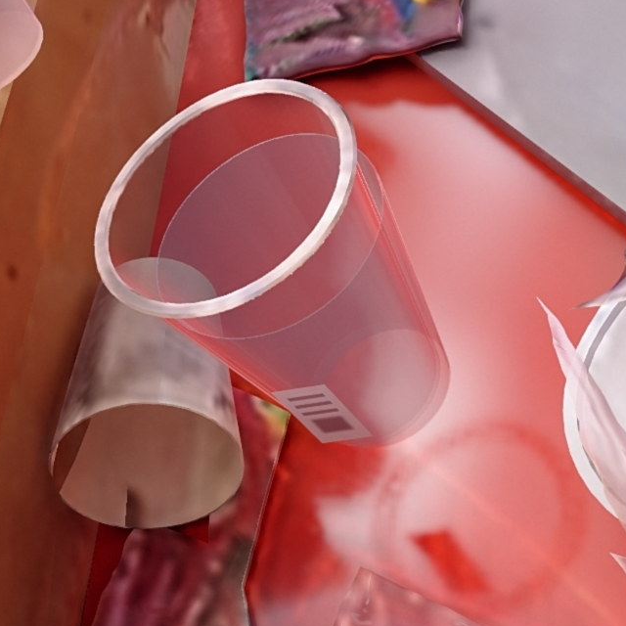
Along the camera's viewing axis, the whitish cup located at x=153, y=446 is 0.54 meters out.
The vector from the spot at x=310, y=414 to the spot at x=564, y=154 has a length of 0.16 meters.
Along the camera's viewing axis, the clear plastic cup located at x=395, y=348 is 0.44 meters out.
